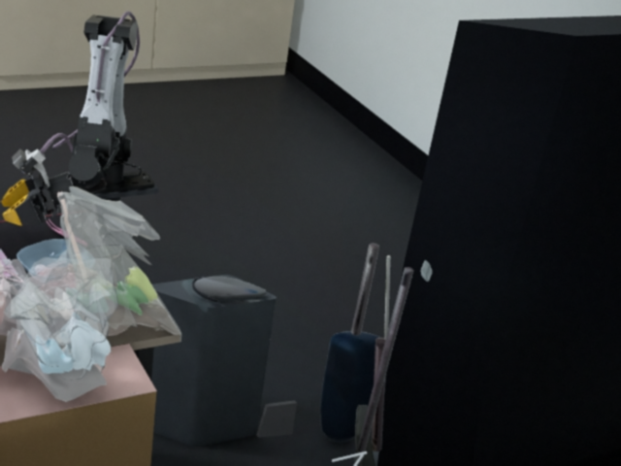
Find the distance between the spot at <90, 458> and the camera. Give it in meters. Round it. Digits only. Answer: 1.7
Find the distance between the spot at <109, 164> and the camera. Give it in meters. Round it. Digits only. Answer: 2.0
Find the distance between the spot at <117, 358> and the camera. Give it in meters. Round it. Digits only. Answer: 1.8
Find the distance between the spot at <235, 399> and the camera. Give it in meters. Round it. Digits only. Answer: 2.5
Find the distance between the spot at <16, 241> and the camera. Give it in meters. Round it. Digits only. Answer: 2.1
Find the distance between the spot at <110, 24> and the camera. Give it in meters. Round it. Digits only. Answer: 2.1
